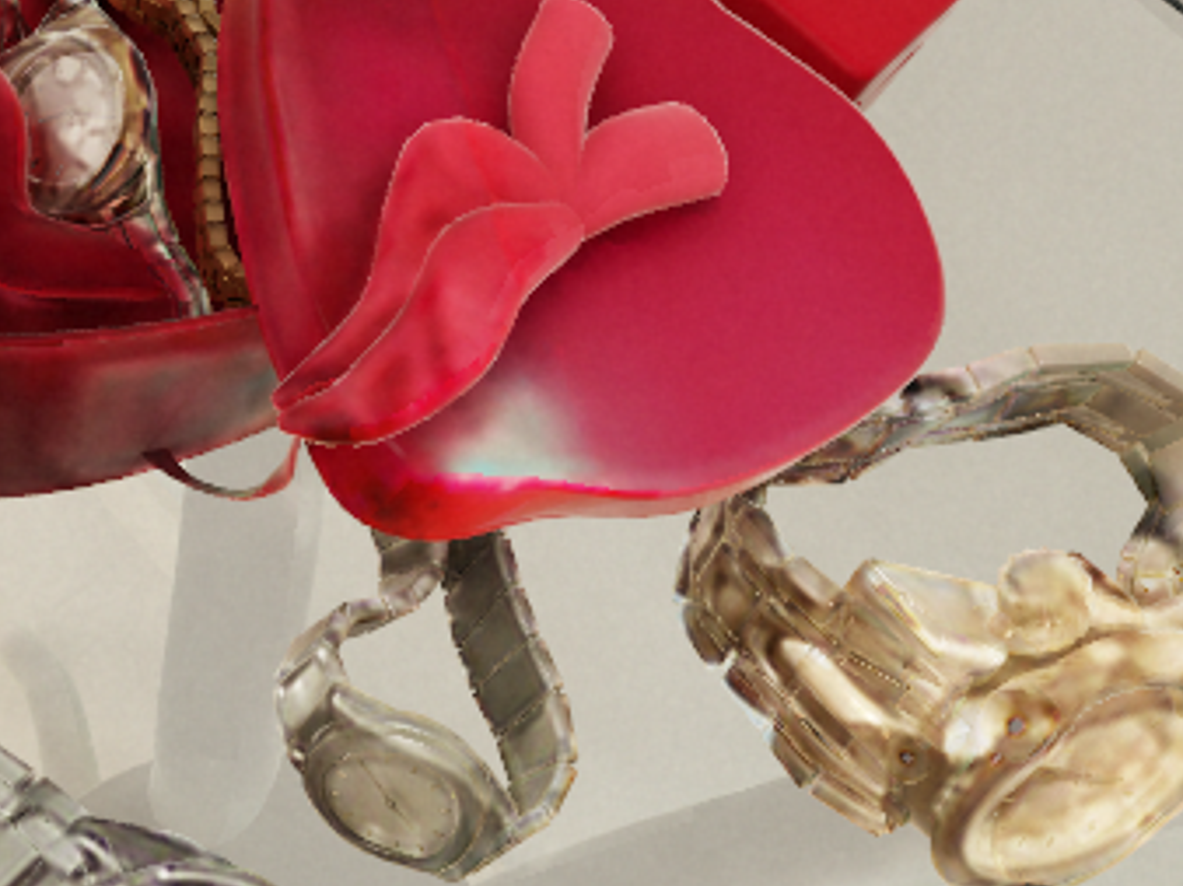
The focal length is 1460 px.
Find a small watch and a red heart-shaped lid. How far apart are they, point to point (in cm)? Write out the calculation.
Small watch: at (397, 807), depth: about 20.6 cm
Red heart-shaped lid: at (708, 302), depth: about 22.5 cm
Difference across the image: about 8.6 cm
Depth difference = 22.5 - 20.6 = 1.9 cm
Straight-line distance = sqrt(difference across the image^2 + depth difference^2) = sqrt(8.6^2 + 1.9^2) = 8.8 cm
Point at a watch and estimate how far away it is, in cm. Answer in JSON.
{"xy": [75, 148], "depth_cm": 23.0}
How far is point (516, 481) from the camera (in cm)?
19.5
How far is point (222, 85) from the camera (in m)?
0.219
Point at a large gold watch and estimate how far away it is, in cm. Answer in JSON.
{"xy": [1013, 677], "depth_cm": 20.9}
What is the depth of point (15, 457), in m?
0.215
